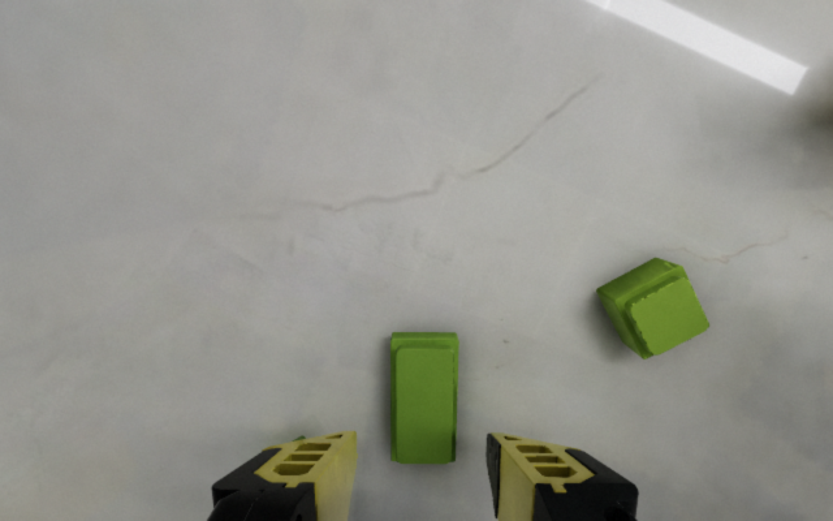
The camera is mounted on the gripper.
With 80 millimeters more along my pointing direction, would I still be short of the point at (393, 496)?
No.
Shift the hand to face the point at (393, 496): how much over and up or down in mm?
14 millimeters to the left / 59 millimeters down.
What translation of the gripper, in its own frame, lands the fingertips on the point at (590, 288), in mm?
80 millimeters to the right / 54 millimeters up / 35 millimeters forward.
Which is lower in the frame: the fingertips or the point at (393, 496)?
The point at (393, 496).
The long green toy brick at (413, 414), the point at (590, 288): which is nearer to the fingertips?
The long green toy brick at (413, 414).
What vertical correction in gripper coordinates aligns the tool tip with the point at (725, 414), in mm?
11 millimeters down.
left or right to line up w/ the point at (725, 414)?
Right.
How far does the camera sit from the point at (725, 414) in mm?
210 millimeters.
